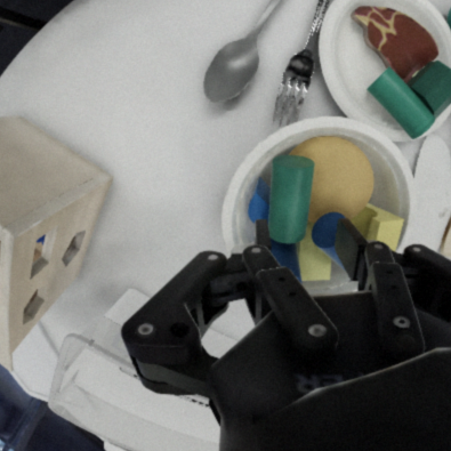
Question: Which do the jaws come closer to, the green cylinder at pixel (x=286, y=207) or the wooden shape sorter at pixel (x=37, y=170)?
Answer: the green cylinder

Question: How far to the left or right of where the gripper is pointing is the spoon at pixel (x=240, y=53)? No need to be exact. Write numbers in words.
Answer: left by four centimetres

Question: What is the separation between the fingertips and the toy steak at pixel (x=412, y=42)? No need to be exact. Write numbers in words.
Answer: twenty centimetres

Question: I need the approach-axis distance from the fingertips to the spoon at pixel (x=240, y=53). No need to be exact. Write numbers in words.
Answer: nine centimetres

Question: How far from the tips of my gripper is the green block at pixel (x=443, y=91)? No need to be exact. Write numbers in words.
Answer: seventeen centimetres

